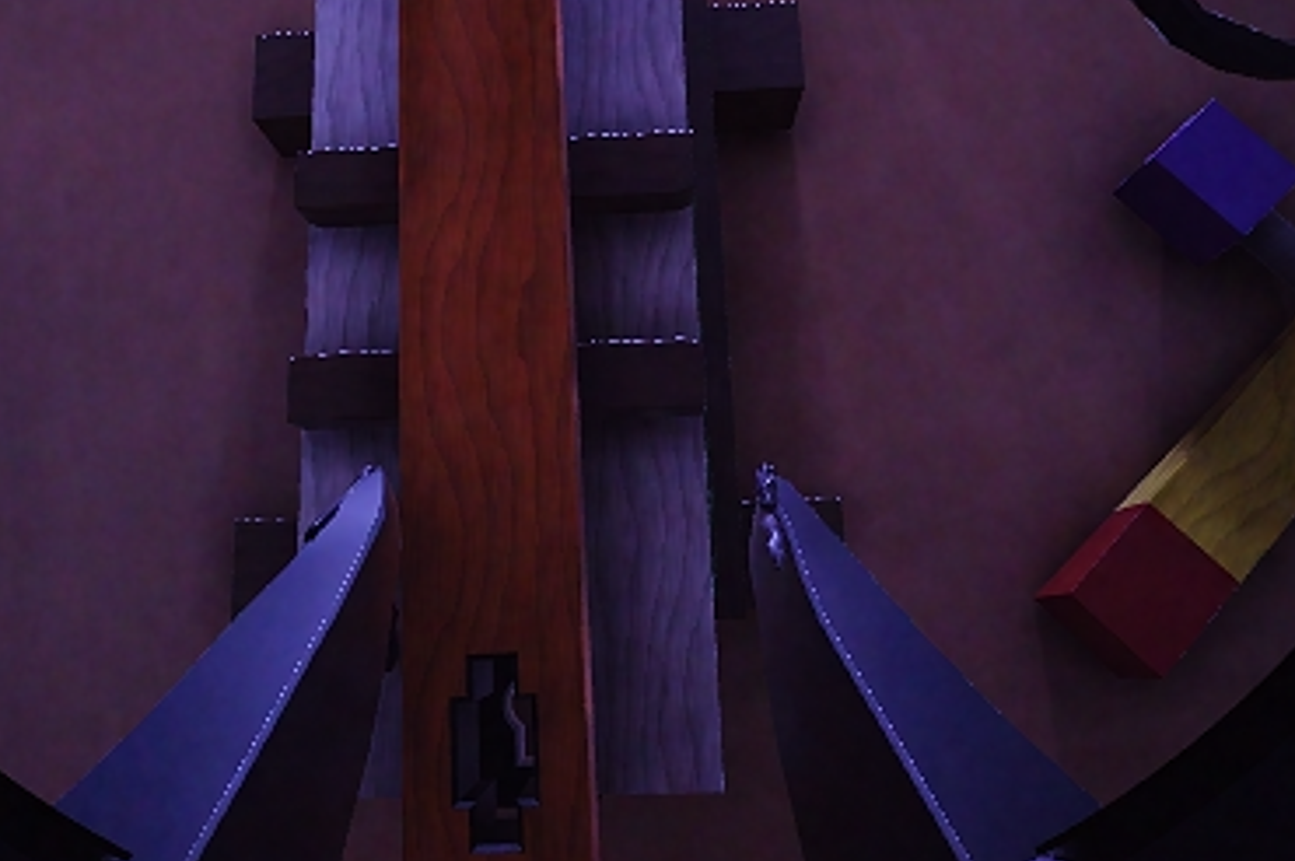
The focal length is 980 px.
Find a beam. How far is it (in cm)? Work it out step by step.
Position in the image: (481, 113)
Endpoints: (399, 406), (577, 405)
Apparent size = sqrt((577 - 399)**2 + (406 - 405)**2) = 178 px
Actual size ~ 2.7 cm
Depth = focal length * actual size / apparent size = 980 * 2.7 / 178 = 14.9 cm
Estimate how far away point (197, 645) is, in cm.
24.6
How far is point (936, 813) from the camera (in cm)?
7.4
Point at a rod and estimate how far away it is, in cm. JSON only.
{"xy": [1219, 155], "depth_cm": 23.7}
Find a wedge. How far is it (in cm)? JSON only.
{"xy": [1188, 516], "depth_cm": 22.4}
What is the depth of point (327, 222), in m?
0.181
